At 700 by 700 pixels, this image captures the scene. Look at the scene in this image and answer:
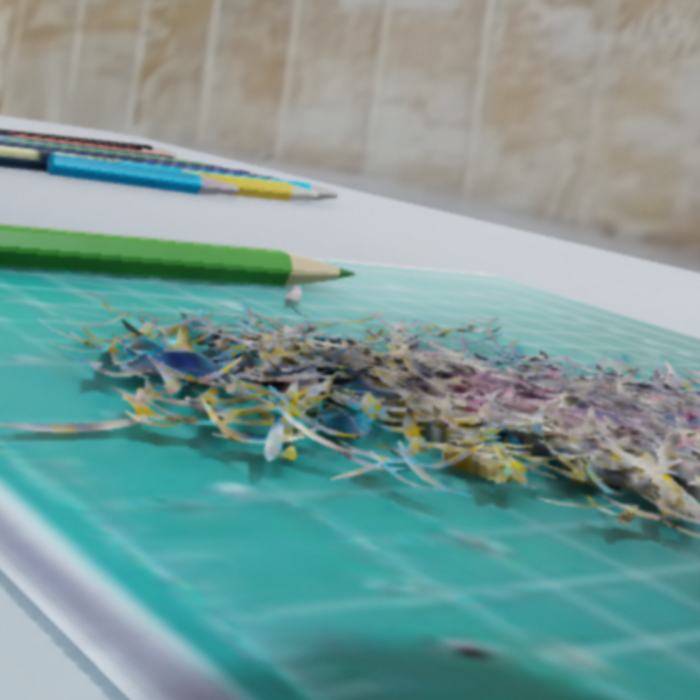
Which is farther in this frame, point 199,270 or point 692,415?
point 199,270

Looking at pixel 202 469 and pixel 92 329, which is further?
pixel 92 329

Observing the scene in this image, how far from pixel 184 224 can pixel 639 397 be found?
20.7 cm

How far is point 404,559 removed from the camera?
120 millimetres

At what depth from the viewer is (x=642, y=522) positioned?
0.484 ft

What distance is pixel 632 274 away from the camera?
1.609 feet

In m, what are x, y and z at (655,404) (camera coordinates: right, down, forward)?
(0.046, 0.008, 0.196)

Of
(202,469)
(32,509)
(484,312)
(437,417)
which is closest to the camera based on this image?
(32,509)

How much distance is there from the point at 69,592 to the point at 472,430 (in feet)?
0.241

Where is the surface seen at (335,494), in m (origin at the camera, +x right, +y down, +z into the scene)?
(-0.002, 0.015, 0.136)

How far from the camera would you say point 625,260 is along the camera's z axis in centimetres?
54.8

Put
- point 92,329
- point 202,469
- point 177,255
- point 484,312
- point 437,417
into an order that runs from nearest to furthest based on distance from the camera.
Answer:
point 202,469 → point 437,417 → point 92,329 → point 177,255 → point 484,312

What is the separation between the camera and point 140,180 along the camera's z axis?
0.467m

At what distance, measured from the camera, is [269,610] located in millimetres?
102

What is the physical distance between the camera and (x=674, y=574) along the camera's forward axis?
13.1 cm

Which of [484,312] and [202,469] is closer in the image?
[202,469]

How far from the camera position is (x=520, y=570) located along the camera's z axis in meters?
0.123

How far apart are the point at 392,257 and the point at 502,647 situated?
0.294 m

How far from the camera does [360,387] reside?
17.4cm

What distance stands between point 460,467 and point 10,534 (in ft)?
0.196

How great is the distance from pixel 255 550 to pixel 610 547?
0.136ft

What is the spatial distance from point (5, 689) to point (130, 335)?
101 mm

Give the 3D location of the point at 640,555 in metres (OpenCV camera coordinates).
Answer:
(0.030, 0.021, 0.135)
